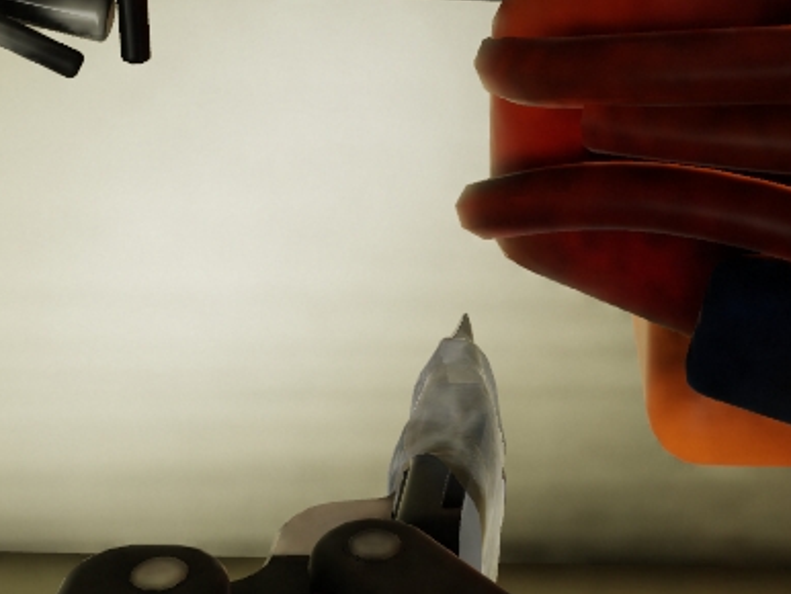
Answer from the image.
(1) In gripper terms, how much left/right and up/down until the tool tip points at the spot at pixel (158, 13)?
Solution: Left by 4.6 inches, up by 1.6 inches
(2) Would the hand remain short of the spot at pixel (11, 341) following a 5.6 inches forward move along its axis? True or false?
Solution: False
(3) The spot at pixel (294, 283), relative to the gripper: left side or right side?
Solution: Left
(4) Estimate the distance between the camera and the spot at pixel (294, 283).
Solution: 10.1 inches
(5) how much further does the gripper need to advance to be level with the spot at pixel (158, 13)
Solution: 2.8 inches
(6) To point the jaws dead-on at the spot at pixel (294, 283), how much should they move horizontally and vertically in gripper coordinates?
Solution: Left by 3.6 inches, down by 0.6 inches
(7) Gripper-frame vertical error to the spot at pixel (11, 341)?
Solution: Down by 1.2 inches
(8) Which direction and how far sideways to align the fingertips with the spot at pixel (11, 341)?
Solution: Left by 6.0 inches
